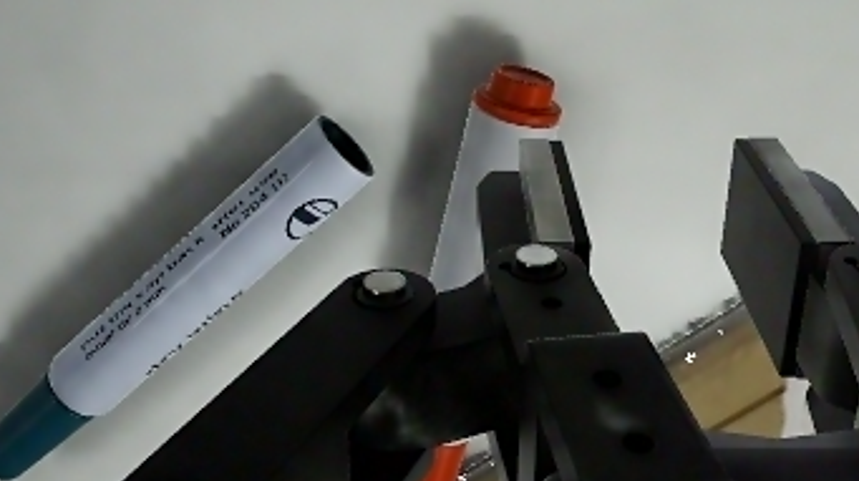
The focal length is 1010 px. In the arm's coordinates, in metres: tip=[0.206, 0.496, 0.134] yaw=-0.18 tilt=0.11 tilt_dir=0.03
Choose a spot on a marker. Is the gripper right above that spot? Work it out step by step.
Marker: pixel (202, 288)
Where the gripper would land: (557, 63)
Offset right in the picture ~ -0.083 m
Offset up in the picture ~ -0.045 m
Picture right, in the arm's axes = (cos(yaw), sin(yaw)) = (cos(-0.18), sin(-0.18)) = (0.984, -0.179)
Picture up, in the arm's axes = (-sin(yaw), cos(yaw)) = (0.179, 0.984)
Move = offset right * picture right + offset up * picture up = -0.083 * (0.984, -0.179) + (-0.045) * (0.179, 0.984) = (-0.090, -0.029) m
Target = tip + move = (0.206, 0.496) + (-0.090, -0.029) = (0.116, 0.467) m
Distance to move = sqrt((-0.090)**2 + (-0.029)**2) = 0.095 m
Lined up (within 0.02 m)? 0.095 >= 0.02, so no
